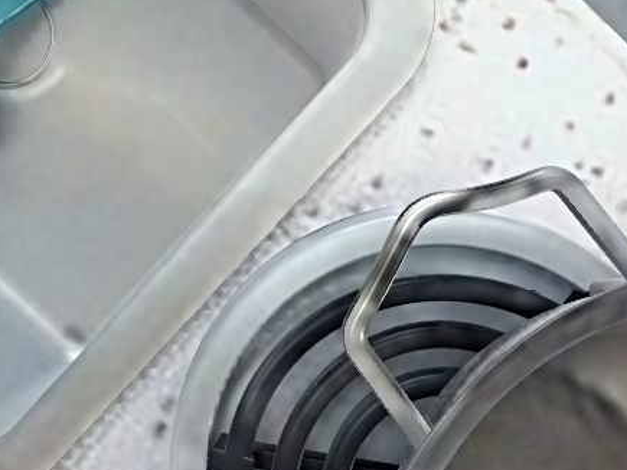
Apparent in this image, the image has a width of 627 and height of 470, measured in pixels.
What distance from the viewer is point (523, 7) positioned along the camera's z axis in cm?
14.0

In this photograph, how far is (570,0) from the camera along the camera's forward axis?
0.457 ft

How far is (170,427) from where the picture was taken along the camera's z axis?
141mm

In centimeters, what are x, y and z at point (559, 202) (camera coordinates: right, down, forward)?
(6.4, -0.7, 13.8)

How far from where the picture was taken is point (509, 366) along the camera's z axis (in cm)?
6.2

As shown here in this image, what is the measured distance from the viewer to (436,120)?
0.459 ft

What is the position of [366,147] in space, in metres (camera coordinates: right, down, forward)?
(0.014, -0.021, 0.141)

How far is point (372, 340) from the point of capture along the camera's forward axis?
122 millimetres

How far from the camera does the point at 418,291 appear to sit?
120 mm

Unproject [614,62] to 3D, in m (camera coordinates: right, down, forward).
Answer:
(0.077, -0.043, 0.138)

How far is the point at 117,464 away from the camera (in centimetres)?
14.1

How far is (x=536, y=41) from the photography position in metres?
0.14
